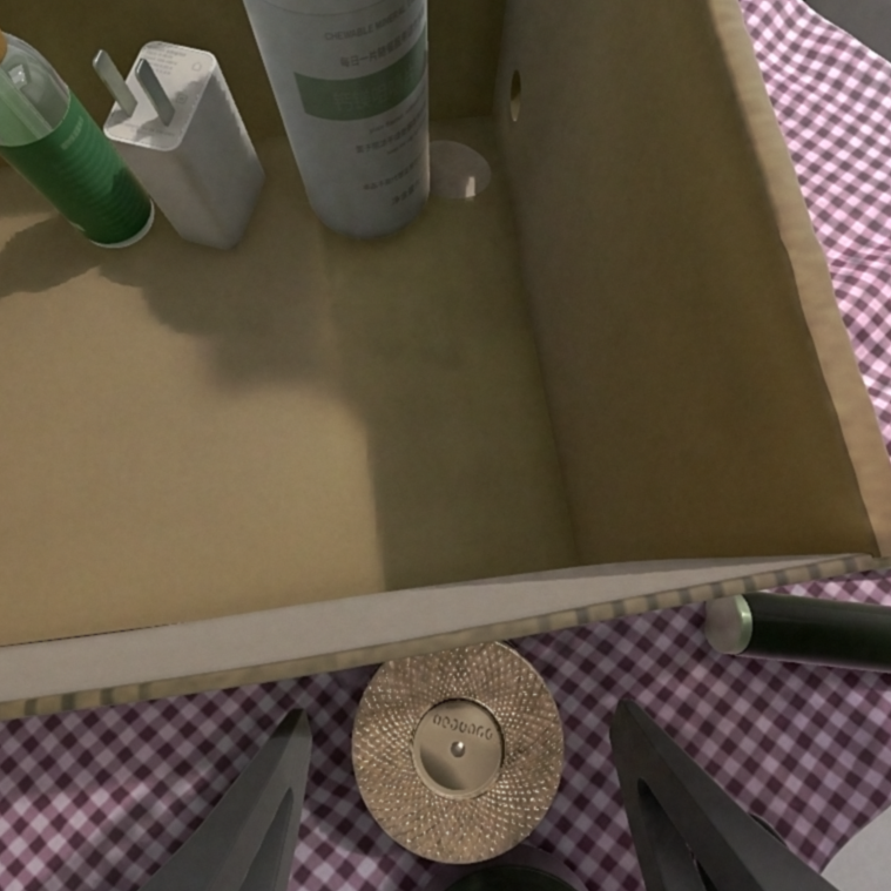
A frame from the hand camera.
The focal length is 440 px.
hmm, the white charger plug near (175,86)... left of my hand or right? Left.
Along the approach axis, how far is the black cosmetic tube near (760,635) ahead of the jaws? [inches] Approx. 1.2 inches.
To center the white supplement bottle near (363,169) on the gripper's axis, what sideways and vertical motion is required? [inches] Left: 1.2 inches and up: 4.8 inches.
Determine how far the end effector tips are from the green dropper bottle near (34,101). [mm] Approx. 211 millimetres.
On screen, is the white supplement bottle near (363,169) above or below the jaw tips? Above.
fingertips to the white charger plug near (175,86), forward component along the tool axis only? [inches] Approx. 4.8 inches.
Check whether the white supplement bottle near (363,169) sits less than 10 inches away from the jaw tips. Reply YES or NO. YES.
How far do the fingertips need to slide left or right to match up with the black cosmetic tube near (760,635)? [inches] Right: 3.6 inches.
